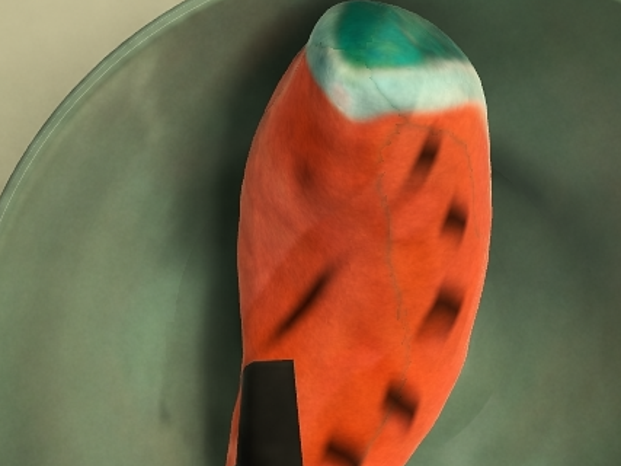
Depth of the toy watermelon slice @ <377, 89> from the viewer? Measure in meters. Answer in JSON.
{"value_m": 0.204}
Looking at this photo, is the spot at <102, 226> or the spot at <31, 51> farther from where the picture was taken? Answer in JSON.
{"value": "spot at <31, 51>"}
Give me the depth of the spot at <53, 424>. Measure in meters. Answer in JSON.
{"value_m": 0.250}
camera to the spot at <301, 391> distance pls
Measure in meters. Answer in JSON.
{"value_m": 0.258}
